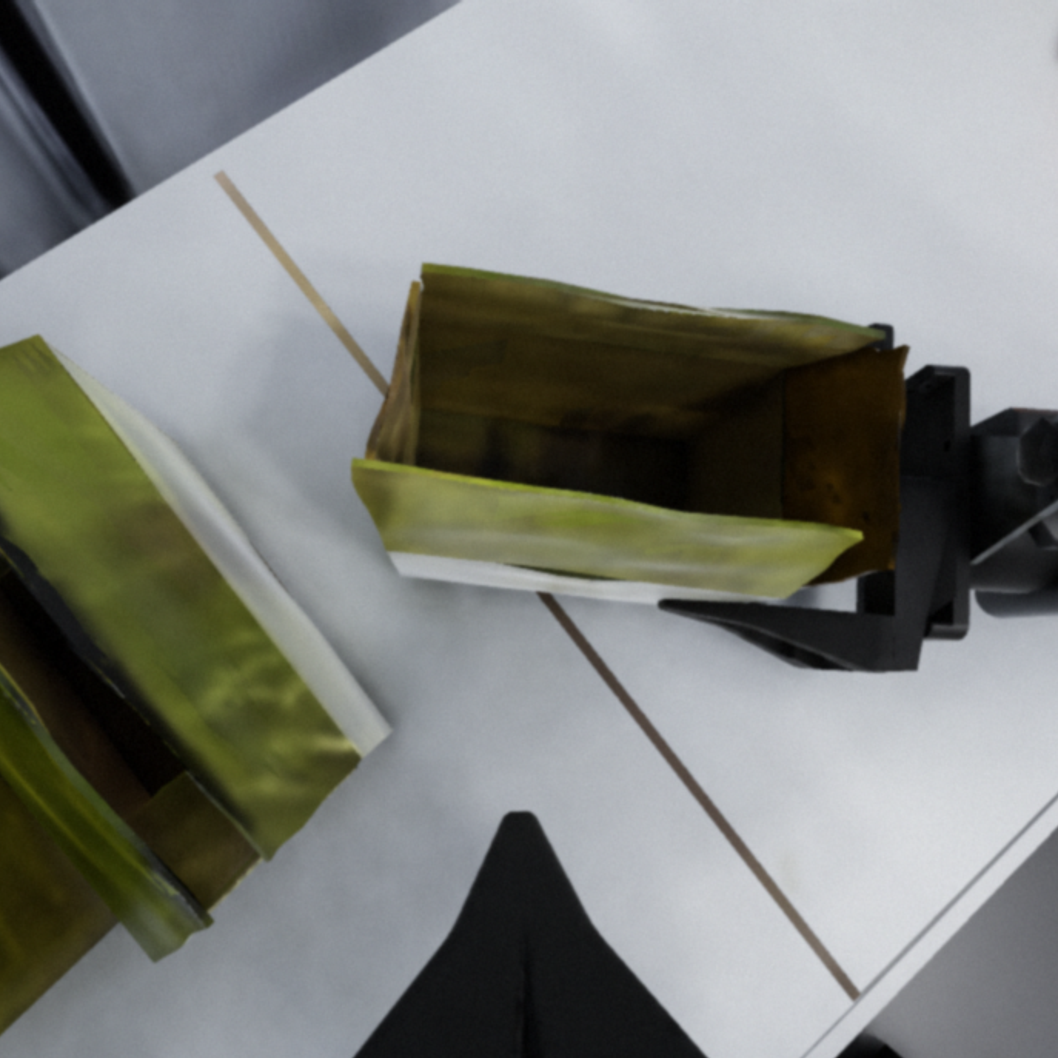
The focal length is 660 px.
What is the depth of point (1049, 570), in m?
0.248
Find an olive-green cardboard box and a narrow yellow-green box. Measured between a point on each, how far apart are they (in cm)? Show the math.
Olive-green cardboard box: at (552, 478), depth: about 30.1 cm
Narrow yellow-green box: at (45, 524), depth: about 17.2 cm
Difference across the image: about 14.4 cm
Depth difference = 30.1 - 17.2 = 12.9 cm
Distance = sqrt(difference across the image^2 + depth difference^2) = sqrt(14.4^2 + 12.9^2) = 19.3 cm
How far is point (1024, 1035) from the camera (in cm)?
51.5
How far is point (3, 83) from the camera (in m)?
0.272
